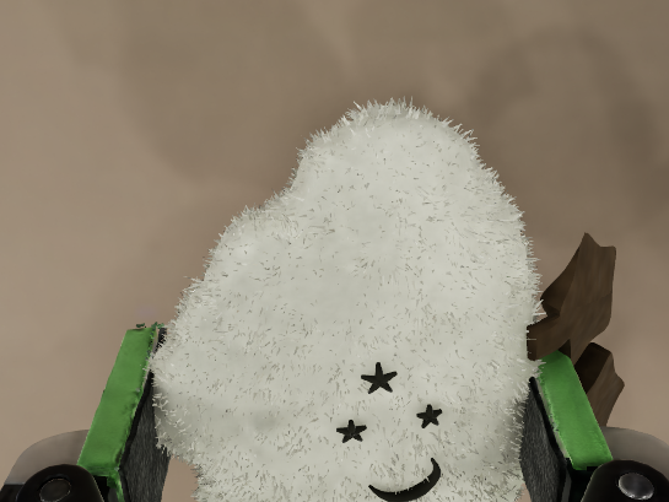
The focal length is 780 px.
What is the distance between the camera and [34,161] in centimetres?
18.8

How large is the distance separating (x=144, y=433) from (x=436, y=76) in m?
0.102

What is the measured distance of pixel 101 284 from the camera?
20.7 cm

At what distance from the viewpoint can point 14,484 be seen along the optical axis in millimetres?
122

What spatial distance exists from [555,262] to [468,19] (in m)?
0.068

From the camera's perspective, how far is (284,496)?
0.465 feet

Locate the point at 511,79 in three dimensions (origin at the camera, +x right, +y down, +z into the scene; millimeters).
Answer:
(40, -39, 179)

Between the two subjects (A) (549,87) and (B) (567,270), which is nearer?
(B) (567,270)

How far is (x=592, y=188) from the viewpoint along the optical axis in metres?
0.193

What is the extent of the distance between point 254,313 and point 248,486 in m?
0.038

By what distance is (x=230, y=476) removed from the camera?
0.142 m

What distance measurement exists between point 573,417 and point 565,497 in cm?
1.3

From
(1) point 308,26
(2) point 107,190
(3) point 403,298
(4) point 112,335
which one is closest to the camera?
(3) point 403,298

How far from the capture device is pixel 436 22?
172mm

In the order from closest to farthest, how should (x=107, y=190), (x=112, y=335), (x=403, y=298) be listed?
1. (x=403, y=298)
2. (x=107, y=190)
3. (x=112, y=335)

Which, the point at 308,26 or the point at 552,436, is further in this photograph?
the point at 308,26

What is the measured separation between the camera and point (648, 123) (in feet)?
0.606

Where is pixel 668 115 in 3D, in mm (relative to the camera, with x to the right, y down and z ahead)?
(77, -31, 184)

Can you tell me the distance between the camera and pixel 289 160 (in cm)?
18.8

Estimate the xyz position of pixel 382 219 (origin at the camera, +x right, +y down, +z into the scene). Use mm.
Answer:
(7, -5, 117)

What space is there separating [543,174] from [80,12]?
0.375 ft

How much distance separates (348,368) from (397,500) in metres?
0.031

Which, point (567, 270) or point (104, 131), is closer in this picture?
point (567, 270)
